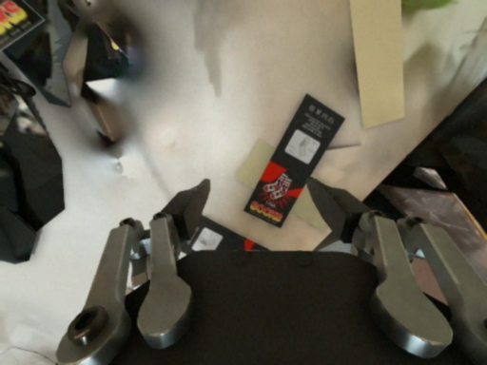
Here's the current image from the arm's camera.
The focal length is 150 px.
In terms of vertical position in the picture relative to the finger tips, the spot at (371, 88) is further up.
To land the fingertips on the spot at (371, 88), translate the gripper 0.158 metres right, 0.089 metres up and 0.112 metres forward.
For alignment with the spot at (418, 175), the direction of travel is right.
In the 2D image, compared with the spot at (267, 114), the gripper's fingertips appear lower.
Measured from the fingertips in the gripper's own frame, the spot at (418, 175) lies 0.285 metres right, 0.038 metres down and 0.117 metres forward.
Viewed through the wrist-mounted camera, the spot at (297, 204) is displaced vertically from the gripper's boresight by 0.068 metres down.
